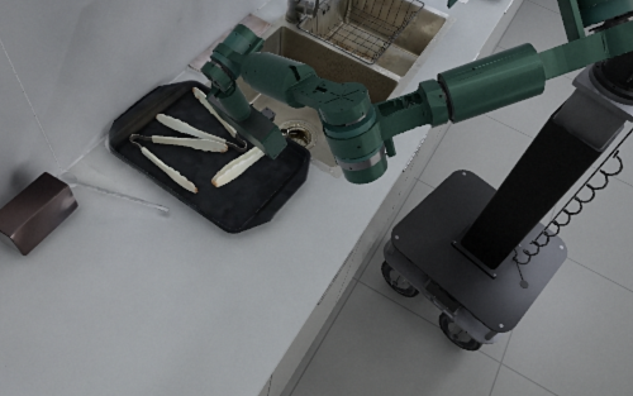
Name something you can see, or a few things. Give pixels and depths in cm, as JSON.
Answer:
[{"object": "clear plastic spoon", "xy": [74, 181], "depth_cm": 104.4}, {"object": "grey tap", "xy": [299, 6], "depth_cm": 140.1}, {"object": "dark brown box", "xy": [43, 214], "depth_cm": 93.1}]

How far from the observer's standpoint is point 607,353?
190.5cm

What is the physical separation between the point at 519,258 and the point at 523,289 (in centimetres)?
11.0

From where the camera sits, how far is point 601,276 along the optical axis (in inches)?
82.80

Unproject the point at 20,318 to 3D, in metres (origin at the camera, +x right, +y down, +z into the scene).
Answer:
(-0.514, 0.209, 0.882)

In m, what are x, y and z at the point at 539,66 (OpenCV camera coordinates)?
(0.262, -0.155, 0.586)

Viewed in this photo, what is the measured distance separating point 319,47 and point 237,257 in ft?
2.311

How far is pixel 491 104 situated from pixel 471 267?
1.088 meters

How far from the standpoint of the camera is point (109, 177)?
1068 mm

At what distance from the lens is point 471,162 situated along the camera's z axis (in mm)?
2378

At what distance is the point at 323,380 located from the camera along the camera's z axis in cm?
171.9

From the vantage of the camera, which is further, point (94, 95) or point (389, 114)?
point (94, 95)

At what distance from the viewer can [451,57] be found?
56.97 inches

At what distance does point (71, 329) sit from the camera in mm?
881

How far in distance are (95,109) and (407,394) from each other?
1338 millimetres

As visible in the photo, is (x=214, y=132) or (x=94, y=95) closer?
(x=94, y=95)

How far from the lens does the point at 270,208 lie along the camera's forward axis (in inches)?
41.28

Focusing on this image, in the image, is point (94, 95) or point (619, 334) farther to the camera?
point (619, 334)
